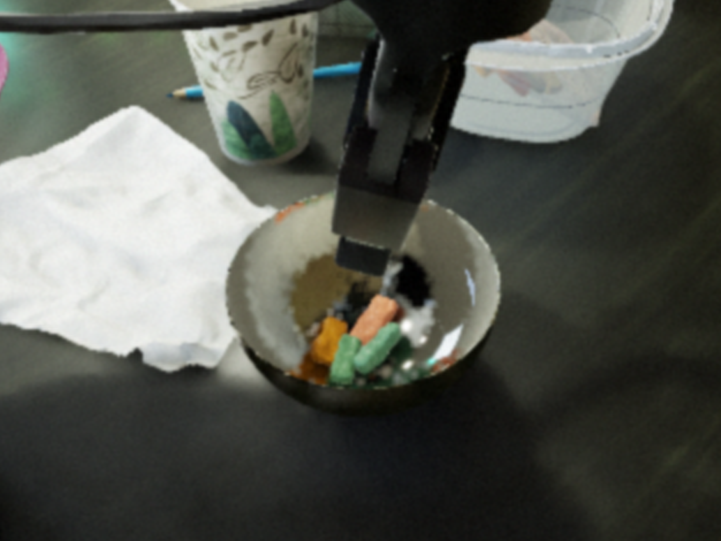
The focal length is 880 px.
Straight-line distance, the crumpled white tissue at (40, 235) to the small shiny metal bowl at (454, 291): 10in.
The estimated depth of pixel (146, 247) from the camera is 19in.
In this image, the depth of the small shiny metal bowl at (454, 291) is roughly 17in.
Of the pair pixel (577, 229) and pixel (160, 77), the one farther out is pixel (160, 77).
